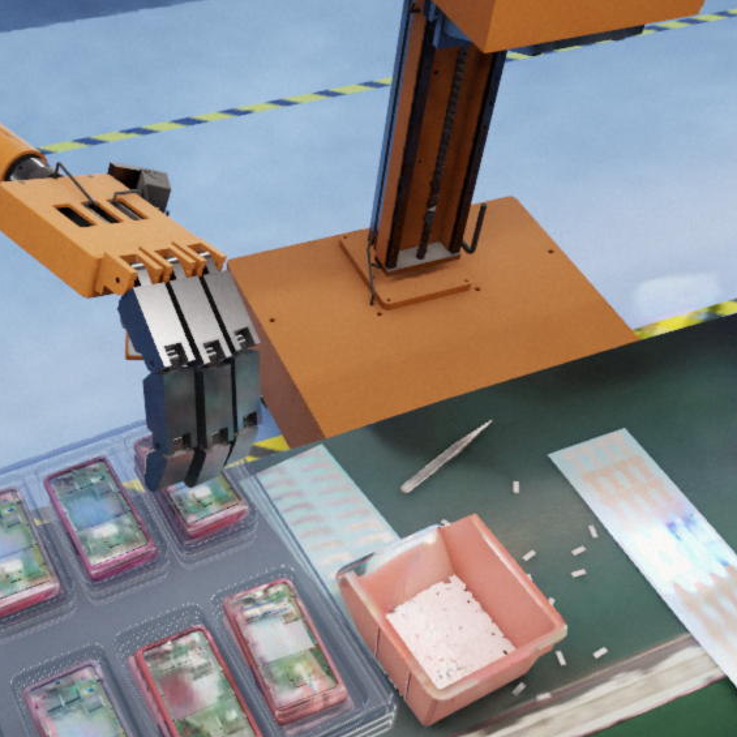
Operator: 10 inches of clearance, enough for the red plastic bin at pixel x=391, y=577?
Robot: Yep.
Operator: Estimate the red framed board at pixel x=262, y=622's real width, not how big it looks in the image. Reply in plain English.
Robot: The width across the red framed board at pixel x=262, y=622 works out to 2.5 inches.
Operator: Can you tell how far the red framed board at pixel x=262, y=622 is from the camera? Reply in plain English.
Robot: Along the camera's viewing axis, the red framed board at pixel x=262, y=622 is 34.7 inches out.
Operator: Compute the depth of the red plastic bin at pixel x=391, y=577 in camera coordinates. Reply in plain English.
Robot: By my estimate, the red plastic bin at pixel x=391, y=577 is 37.1 inches from the camera.
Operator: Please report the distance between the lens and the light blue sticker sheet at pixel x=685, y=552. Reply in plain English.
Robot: The distance from the camera to the light blue sticker sheet at pixel x=685, y=552 is 39.3 inches.
